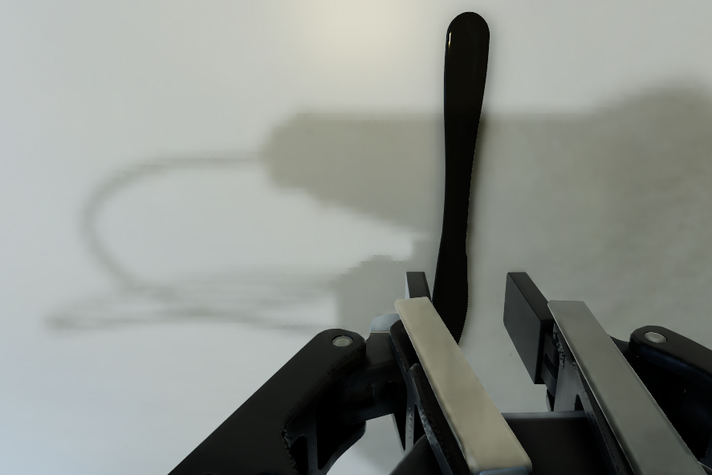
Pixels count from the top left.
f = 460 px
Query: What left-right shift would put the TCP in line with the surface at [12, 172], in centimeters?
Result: Left by 20.5cm
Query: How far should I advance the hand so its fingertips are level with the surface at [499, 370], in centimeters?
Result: About 6.6cm
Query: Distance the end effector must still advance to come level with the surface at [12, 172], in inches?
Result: About 2.8in
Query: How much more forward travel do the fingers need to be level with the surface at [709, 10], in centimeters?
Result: About 6.3cm
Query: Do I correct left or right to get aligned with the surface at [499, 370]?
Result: Right
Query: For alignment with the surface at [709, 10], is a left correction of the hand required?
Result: No
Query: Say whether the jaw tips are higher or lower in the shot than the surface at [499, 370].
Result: Higher
